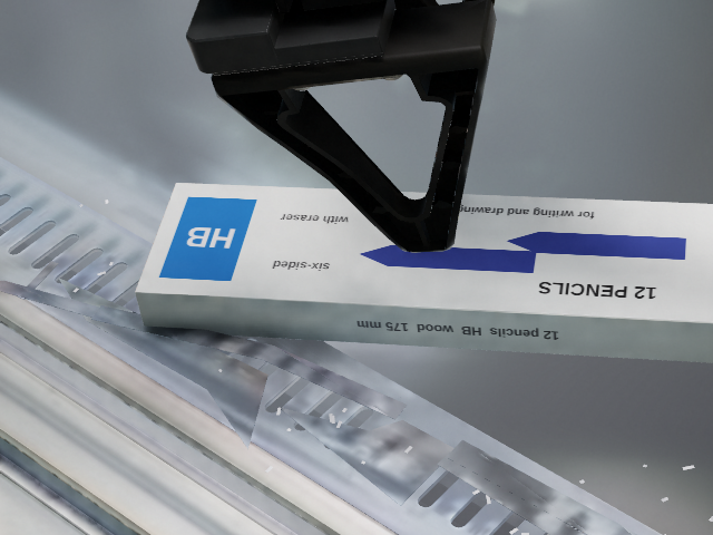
How far off is the spot at pixel <643, 239> from whoever took this picture (centimetres)? -> 49.2
In the actual world, the spot at pixel <428, 272> is how far from the spot at pixel <318, 261> (centimetres)? -> 3.2
Could you work out the distance between the spot at pixel <174, 192> and the spot at pixel <225, 268> (centimetres)? -> 3.9
The spot at pixel <318, 261> is how far from the camera (centimetres)? -> 49.9
Taking 90 cm as the threshold, is the spot at pixel <174, 192> beyond it from the camera? -> No
